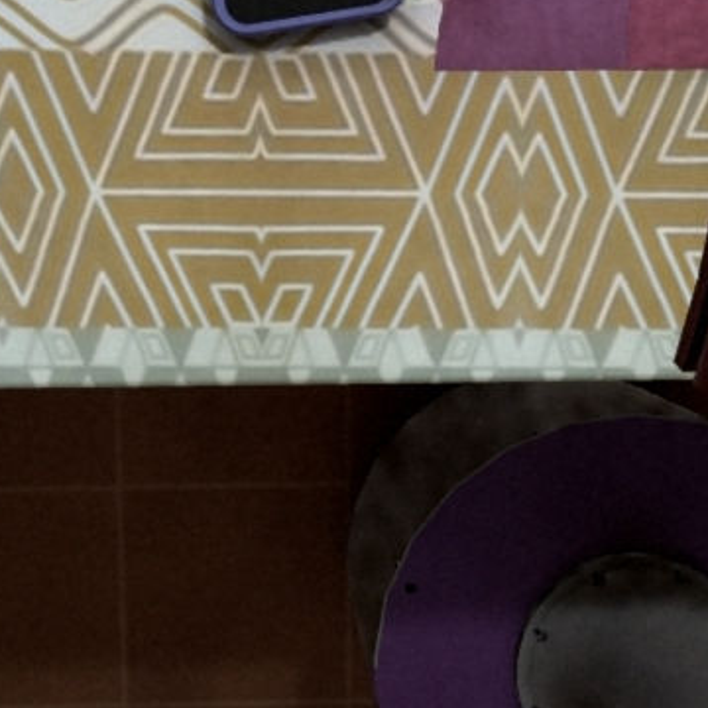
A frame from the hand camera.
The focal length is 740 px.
What's the depth of the surface at (x=600, y=176) in this frame? Roughly is fine.
Answer:
12 inches
Say which is more distant from the camera: the surface at (x=288, y=565) or the surface at (x=392, y=524).
Answer:
the surface at (x=288, y=565)
Of the surface at (x=663, y=602) and the surface at (x=150, y=496), which is a longer way from the camera?
Answer:
the surface at (x=150, y=496)
Along the viewing direction, how far away is the surface at (x=235, y=109)? Roughly is fine.
Answer:
11 inches
Estimate the distance between the camera and the surface at (x=512, y=502). Roughly is fine.
Answer:
33 inches
